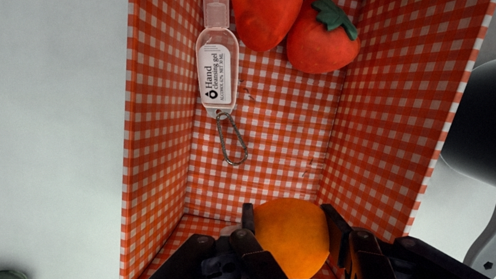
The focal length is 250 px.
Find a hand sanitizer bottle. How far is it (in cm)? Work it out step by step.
Position in the image: (219, 52)
Edge pixels: (198, 78), (237, 75)
Apparent size = √((237 − 198)² + (78 − 75)²) = 39 px
True size ≈ 3.2 cm
Depth = focal length × true size ÷ apparent size = 250 × 3.2 ÷ 39 = 20.5 cm
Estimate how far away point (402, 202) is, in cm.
15.7
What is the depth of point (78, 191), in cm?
25.4
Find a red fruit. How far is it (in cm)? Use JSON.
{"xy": [313, 52], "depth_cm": 17.1}
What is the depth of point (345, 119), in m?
0.214
